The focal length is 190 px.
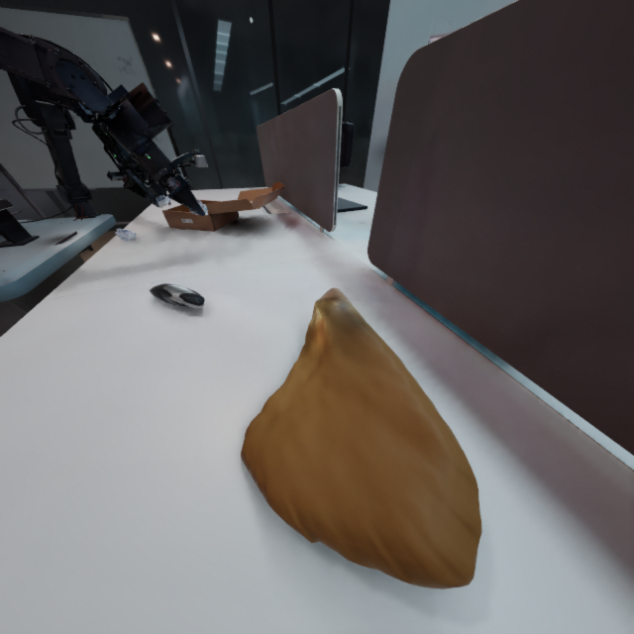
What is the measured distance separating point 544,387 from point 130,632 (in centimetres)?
42.6

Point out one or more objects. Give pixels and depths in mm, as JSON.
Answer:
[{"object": "brown cardboard box", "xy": [220, 217], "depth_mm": 724}, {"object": "brown paper bag", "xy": [332, 413], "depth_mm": 171}]

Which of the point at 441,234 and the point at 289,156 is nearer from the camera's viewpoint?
the point at 441,234

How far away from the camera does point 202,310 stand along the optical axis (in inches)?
14.32

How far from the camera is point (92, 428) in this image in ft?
0.69

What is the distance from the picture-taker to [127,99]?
36.0 centimetres

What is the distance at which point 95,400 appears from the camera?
9.14 inches

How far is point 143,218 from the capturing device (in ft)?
2.72

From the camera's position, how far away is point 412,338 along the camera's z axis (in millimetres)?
316

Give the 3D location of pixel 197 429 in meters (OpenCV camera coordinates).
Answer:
(-0.133, 0.125, 0.210)

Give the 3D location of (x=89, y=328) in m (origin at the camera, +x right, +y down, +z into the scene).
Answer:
(-0.391, 0.020, 0.324)

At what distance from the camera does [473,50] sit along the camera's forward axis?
0.21 metres

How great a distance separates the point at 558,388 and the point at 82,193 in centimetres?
148.0

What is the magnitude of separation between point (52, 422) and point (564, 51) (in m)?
0.62

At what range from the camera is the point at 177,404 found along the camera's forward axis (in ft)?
0.75

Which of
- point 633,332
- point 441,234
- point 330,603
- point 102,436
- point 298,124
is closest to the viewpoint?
point 330,603

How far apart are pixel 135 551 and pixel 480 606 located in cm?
25.5

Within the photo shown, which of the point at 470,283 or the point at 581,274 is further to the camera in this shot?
the point at 470,283
